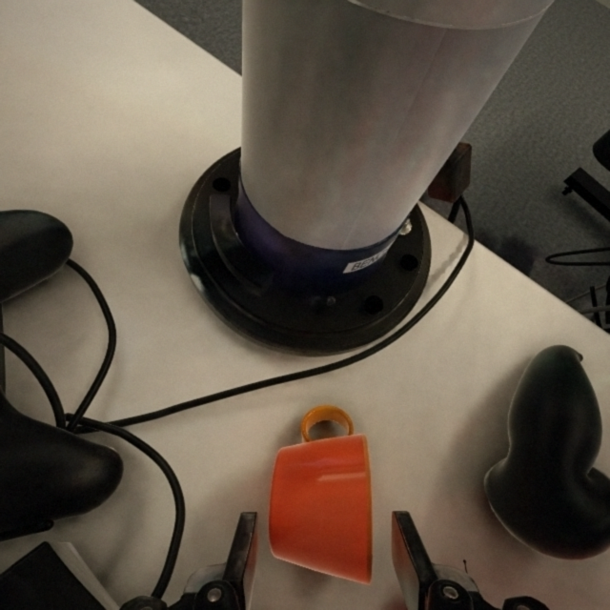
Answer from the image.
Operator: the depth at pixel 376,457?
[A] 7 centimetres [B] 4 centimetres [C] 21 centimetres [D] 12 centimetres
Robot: C
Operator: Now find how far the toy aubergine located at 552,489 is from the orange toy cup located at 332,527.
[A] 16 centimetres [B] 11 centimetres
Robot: B
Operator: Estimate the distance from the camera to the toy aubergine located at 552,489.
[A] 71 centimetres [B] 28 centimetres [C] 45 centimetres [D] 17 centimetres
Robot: D
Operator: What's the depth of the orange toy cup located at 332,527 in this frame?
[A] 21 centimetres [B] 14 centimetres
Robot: B
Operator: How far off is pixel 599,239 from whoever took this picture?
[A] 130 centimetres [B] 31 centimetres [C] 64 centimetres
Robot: A
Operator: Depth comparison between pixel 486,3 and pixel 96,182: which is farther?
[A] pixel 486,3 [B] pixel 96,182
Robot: B
